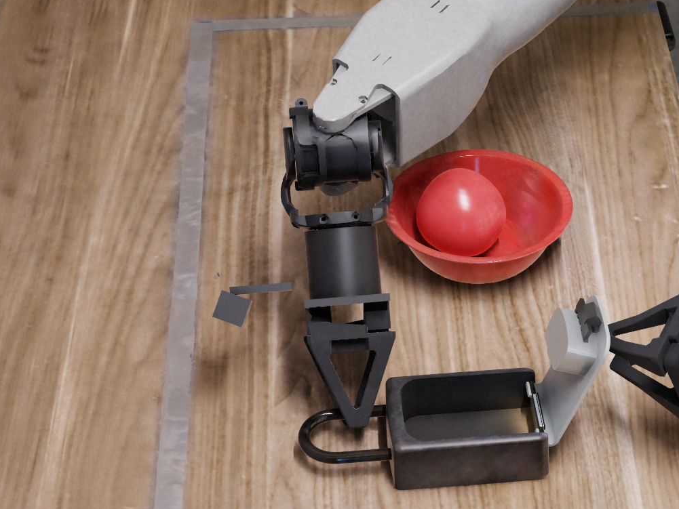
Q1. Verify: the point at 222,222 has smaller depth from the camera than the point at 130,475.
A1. No.

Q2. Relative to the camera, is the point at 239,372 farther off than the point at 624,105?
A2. No.

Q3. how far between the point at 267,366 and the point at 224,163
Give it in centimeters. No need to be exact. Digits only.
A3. 30

